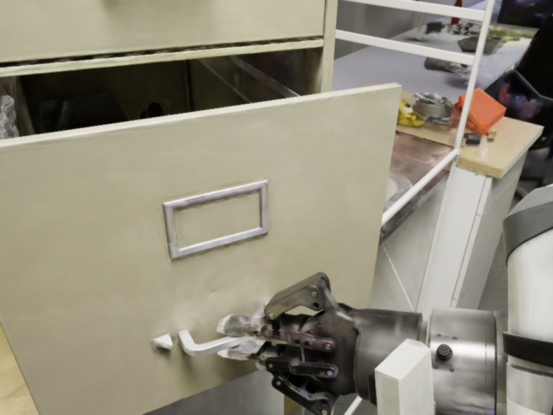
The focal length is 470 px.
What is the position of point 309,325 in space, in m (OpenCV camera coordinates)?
(0.028, 0.100, 0.402)

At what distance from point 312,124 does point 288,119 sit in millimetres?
24

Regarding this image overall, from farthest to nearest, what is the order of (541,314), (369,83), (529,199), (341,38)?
(369,83) > (341,38) > (529,199) > (541,314)

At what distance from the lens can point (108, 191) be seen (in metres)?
0.345

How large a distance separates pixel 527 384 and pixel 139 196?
0.281m

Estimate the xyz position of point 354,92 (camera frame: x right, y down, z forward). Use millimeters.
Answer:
(65, -97, 395)

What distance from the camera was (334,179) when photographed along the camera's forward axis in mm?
433

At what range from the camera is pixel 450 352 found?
0.336m

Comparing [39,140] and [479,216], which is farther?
[479,216]

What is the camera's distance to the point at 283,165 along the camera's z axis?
40.0 cm

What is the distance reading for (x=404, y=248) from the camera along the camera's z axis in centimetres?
154.0

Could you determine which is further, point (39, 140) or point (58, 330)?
point (58, 330)

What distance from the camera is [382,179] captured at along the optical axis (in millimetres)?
460

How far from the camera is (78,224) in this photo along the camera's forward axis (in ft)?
1.141

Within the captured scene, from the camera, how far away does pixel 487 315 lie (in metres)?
0.354

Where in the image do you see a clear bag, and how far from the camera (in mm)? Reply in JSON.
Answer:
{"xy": [6, 125], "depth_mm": 474}

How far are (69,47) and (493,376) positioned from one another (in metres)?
0.428

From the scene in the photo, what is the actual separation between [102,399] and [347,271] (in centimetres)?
26.7
